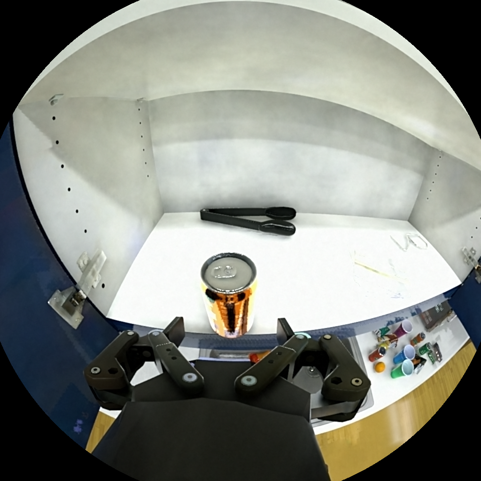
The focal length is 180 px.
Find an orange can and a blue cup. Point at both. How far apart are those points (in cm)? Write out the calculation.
Orange can: at (224, 308), depth ≈ 15.8 cm
Blue cup: at (408, 353), depth ≈ 52.2 cm
Offset across the image ≈ 107.4 cm
Depth offset = 52.2 − 15.8 = 36.4 cm
Straight-line distance = √(offset across the image² + depth offset²) = √(107.4² + 36.4²) = 113.4 cm
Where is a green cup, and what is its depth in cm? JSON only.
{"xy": [394, 374], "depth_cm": 48.8}
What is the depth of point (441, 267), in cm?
28.1
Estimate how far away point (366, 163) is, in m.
0.381
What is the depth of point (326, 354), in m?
0.092
